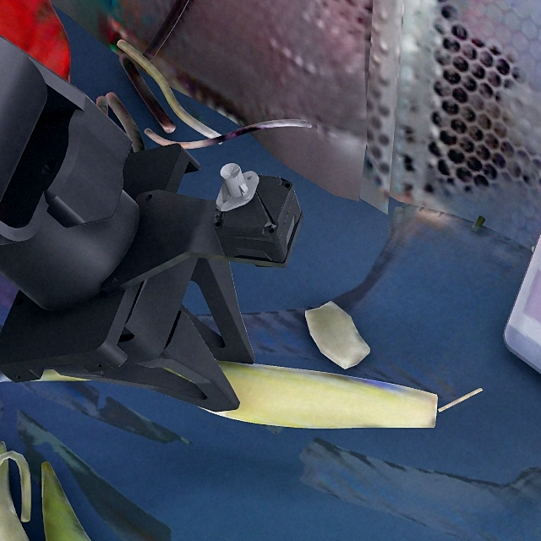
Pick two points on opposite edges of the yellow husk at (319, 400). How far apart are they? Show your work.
Physical span: about 2.5 cm
Edge pixels: (316, 428), (323, 372)
Span in pixels = sqrt((323 - 316)^2 + (428 - 372)^2) = 56 px
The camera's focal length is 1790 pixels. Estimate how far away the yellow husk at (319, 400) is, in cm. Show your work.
Depth = focal length * physical span / span in pixels = 1790 * 2.5 / 56 = 79.9 cm
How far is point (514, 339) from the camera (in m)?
0.868
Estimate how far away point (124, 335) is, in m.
0.695
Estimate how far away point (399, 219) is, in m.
0.969
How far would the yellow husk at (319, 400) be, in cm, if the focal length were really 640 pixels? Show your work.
Depth = focal length * physical span / span in pixels = 640 * 2.5 / 56 = 28.6 cm
